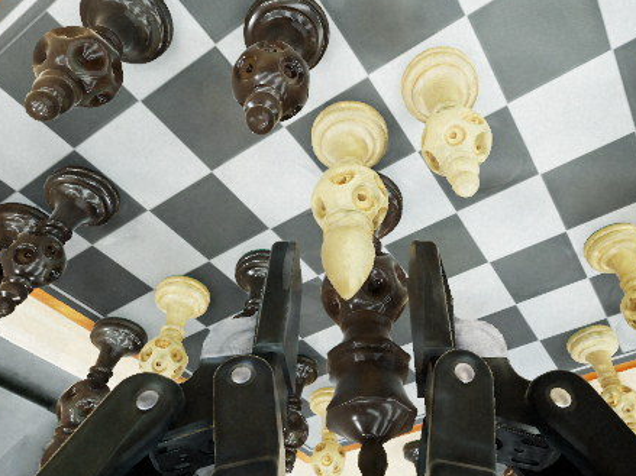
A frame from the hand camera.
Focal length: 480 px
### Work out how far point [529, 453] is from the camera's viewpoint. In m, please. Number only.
0.098

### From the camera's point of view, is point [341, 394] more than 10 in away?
Nope

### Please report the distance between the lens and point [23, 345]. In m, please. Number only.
0.342

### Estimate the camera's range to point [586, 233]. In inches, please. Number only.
8.9

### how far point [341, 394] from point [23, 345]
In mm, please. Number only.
290

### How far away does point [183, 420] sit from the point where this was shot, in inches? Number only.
3.9

